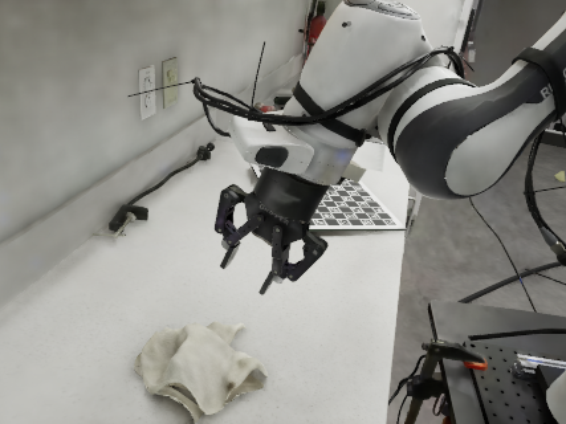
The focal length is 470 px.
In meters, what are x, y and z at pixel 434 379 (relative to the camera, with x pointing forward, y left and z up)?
(0.840, -0.267, -0.297)

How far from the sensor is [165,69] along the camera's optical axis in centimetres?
112.4

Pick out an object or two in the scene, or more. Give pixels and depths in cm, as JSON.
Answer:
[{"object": "cream cloth", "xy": [206, 349], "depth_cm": 67.7}, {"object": "black flexible strip", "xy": [118, 221], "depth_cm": 98.3}]

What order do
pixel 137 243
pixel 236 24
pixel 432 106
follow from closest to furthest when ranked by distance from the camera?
pixel 432 106 → pixel 137 243 → pixel 236 24

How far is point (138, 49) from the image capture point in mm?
1005

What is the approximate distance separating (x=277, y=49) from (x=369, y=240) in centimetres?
127.5

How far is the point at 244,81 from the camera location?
1.718 metres

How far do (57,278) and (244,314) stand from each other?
34.3 centimetres

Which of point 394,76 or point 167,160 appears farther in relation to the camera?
point 167,160

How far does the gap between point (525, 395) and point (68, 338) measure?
28.76 inches

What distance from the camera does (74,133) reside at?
86.1 cm

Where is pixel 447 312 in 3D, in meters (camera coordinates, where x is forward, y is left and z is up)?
(0.960, -0.332, -0.202)

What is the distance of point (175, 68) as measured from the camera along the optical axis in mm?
1174

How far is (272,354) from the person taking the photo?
2.395 ft

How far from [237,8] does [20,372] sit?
1242 millimetres

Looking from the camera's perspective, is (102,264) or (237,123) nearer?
(237,123)

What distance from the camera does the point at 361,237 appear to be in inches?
42.01

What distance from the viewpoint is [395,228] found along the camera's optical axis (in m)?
1.103
